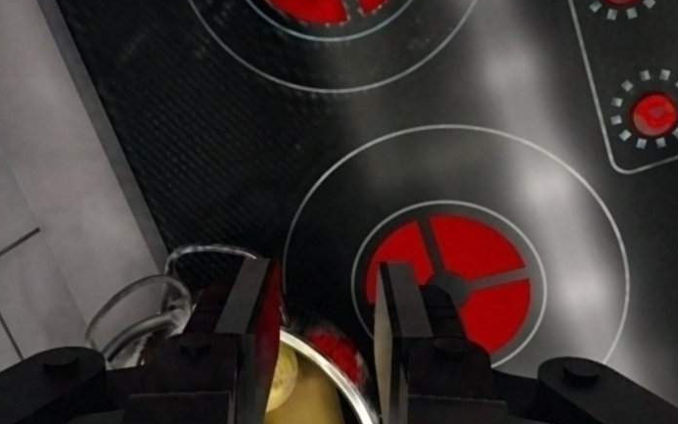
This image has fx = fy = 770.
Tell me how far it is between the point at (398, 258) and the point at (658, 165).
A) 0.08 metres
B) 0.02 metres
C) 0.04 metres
A) 0.08 metres
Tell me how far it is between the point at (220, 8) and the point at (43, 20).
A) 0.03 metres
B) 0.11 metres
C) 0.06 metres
C) 0.06 metres
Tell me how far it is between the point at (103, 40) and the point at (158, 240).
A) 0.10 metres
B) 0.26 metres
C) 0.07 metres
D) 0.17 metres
C) 0.07 metres
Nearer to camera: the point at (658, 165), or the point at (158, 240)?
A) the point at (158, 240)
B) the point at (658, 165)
B) the point at (658, 165)
